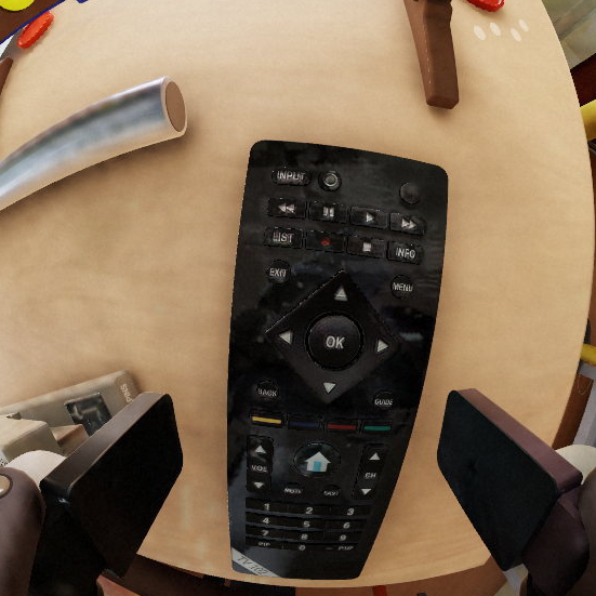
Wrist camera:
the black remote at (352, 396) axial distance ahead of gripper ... 1 cm
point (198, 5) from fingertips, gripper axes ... left 5 cm / up 17 cm / forward 4 cm
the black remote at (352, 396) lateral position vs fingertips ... right 1 cm
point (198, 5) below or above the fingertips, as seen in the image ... above
